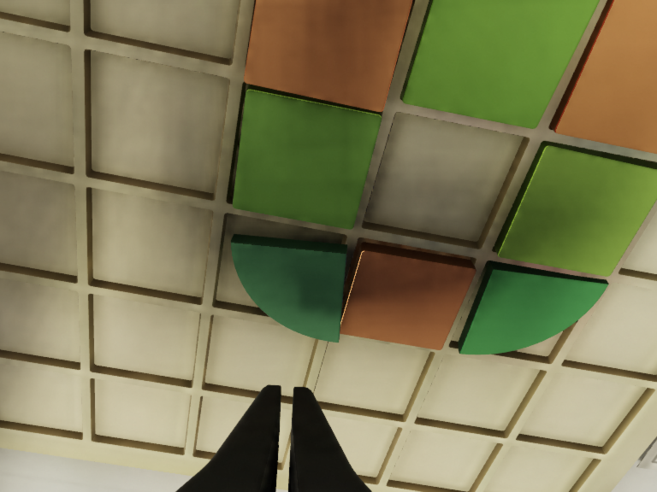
viewer distance to the green square tile at (593, 203) (centimeters) = 12.3
depth of the spot at (497, 419) (centimeters) = 16.7
Euclidean distance the green quarter round tile at (293, 293) to the spot at (652, 113) (centimeters) = 7.9
the green quarter round tile at (293, 293) depth estimate (centimeters) = 13.4
closer: the spot at (476, 293) or the spot at (544, 35) = spot at (544, 35)
camera-to-orange square tile at (647, 102) distance (centimeters) = 11.1
nearest pick (the spot at (541, 364), the spot at (138, 69)) = spot at (138, 69)
measured distance the green square tile at (593, 203) to the orange square tile at (647, 102) (centimeters) = 2.2
